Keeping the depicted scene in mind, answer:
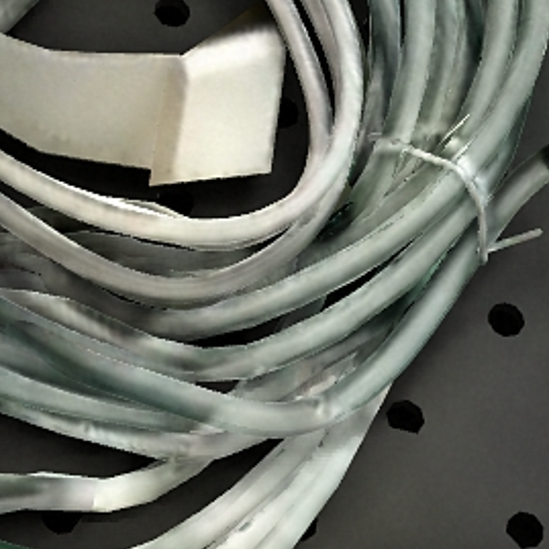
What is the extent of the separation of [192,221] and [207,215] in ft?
0.082

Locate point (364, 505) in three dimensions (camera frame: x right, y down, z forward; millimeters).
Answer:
(14, 35, 318)

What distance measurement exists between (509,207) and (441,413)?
0.034 metres

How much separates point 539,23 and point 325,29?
3.5 cm

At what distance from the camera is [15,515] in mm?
306

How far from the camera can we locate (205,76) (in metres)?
0.337

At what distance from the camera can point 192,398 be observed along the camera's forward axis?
301 millimetres

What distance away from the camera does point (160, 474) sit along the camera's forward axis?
0.308 metres

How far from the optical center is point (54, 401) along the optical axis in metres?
0.303

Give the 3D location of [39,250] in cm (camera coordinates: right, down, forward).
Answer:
(-3.5, -0.4, 31.0)

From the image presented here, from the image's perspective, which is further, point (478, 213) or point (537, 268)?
point (537, 268)

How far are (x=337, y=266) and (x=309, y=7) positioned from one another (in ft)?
0.156

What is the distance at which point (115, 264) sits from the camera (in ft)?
1.018

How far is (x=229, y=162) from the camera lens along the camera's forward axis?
0.330 m

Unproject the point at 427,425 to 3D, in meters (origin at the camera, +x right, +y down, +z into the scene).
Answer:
(0.024, 0.024, 0.326)

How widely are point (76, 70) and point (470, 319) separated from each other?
74mm

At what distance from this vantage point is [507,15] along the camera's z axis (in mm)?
339

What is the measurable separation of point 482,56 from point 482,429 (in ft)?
0.197

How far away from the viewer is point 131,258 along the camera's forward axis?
323 mm
